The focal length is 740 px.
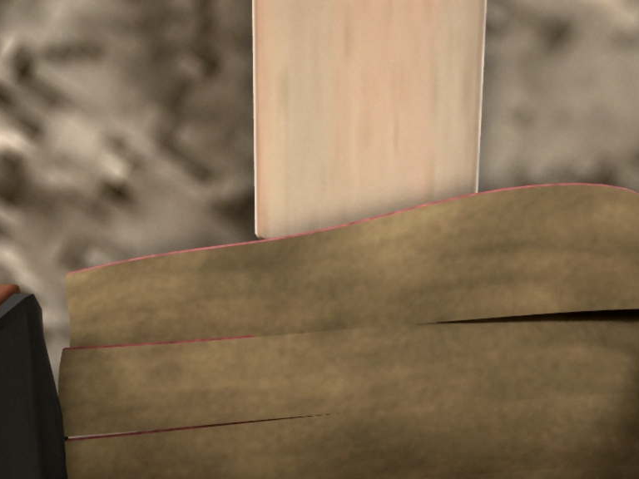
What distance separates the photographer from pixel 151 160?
0.358 feet

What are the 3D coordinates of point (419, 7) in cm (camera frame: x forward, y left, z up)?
(7.8, -1.1, 2.5)

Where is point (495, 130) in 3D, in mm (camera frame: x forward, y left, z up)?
(106, -25, 16)

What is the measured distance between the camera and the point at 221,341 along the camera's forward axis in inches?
3.18

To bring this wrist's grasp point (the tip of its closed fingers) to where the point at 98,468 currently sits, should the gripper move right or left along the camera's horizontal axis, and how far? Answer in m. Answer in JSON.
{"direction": "left", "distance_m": 0.028}

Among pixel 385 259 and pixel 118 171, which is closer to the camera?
pixel 385 259

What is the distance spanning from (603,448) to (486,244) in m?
0.026

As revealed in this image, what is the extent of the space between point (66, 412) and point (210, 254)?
0.023 m

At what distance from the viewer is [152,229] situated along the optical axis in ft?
0.364

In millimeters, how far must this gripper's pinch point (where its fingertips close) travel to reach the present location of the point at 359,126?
30

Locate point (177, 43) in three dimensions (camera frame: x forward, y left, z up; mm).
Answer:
(106, 20, 28)

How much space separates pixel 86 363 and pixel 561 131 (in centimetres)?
7.1

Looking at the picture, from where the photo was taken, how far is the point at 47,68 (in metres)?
0.107

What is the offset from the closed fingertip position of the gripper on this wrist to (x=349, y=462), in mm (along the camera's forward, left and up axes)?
(1, 1, -7)

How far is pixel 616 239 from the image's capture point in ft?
0.248

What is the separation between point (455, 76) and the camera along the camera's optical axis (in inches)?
3.14

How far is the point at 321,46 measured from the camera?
0.080 m

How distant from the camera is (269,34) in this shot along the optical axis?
80mm

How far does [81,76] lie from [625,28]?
0.252ft

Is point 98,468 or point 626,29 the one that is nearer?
point 98,468

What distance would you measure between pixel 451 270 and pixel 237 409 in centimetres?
2.7

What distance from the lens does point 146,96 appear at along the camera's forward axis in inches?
4.22

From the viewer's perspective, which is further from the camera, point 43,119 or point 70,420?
point 43,119
